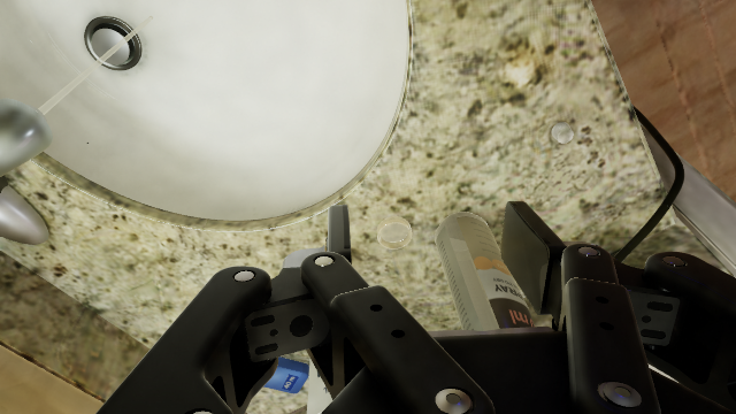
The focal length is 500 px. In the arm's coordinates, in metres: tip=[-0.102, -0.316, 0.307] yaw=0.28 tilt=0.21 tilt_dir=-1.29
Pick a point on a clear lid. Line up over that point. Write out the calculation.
Clear lid: at (388, 235)
Going straight down, the gripper lands at: (368, 5)
Error right in the picture ≈ 0.015 m
Error up in the picture ≈ -0.194 m
Picture right, in the arm's axes = (cos(yaw), sin(yaw)) = (cos(0.28), sin(0.28)) = (0.961, 0.276)
Picture up, in the arm's axes = (-sin(yaw), cos(yaw)) = (-0.276, 0.961)
Move = error right × picture right + error up × picture up = 0.015 × (0.961, 0.276) + (-0.194) × (-0.276, 0.961) = (0.068, -0.182) m
Goal = tip + move = (-0.102, -0.316) + (0.068, -0.182) = (-0.034, -0.498) m
Length of the move = √(0.068² + (-0.182)²) = 0.194 m
Already lined up (within 0.02 m)? 0.194 ≥ 0.02, so no
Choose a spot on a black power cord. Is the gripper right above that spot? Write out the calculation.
Black power cord: at (674, 158)
Going straight down, the gripper lands at: (368, 5)
Error right in the picture ≈ 0.300 m
Error up in the picture ≈ -0.133 m
Picture right, in the arm's axes = (cos(yaw), sin(yaw)) = (cos(0.28), sin(0.28)) = (0.961, 0.276)
Picture up, in the arm's axes = (-sin(yaw), cos(yaw)) = (-0.276, 0.961)
Move = error right × picture right + error up × picture up = 0.300 × (0.961, 0.276) + (-0.133) × (-0.276, 0.961) = (0.325, -0.045) m
Goal = tip + move = (-0.102, -0.316) + (0.325, -0.045) = (0.223, -0.361) m
Length of the move = √(0.325² + (-0.045)²) = 0.328 m
Lined up (within 0.02 m)? 0.328 ≥ 0.02, so no
